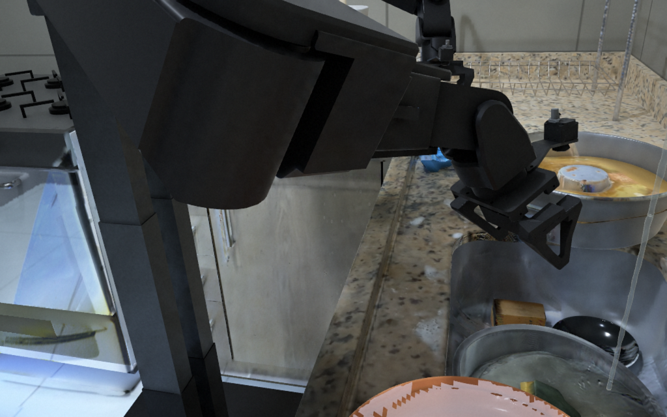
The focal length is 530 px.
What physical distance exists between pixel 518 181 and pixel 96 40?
402 millimetres

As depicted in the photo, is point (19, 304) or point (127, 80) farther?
point (19, 304)

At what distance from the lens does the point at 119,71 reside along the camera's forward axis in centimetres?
26.3

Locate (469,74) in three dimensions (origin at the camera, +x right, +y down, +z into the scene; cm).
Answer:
(28.0, -27.5, 109.8)

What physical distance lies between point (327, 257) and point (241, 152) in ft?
3.730

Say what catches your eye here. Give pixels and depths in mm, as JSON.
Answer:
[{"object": "stove burner cap", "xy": [62, 107], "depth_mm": 1476}, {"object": "metal dish rack", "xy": [608, 4], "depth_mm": 1382}]

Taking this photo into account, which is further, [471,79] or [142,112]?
[471,79]

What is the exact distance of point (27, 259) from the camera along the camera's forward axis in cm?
152.0

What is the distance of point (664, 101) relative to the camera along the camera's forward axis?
3.928ft

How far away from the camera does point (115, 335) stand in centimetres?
161.6

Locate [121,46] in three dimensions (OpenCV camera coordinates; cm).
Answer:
(-10.4, -7.9, 26.2)

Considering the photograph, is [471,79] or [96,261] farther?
[96,261]

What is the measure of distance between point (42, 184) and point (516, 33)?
141.1 cm

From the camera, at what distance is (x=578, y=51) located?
63.04 inches

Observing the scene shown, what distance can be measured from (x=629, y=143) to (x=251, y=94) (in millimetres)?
877

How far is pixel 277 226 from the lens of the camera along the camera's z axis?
138.0 centimetres

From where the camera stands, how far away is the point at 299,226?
1364 millimetres

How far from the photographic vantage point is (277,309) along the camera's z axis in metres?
1.503
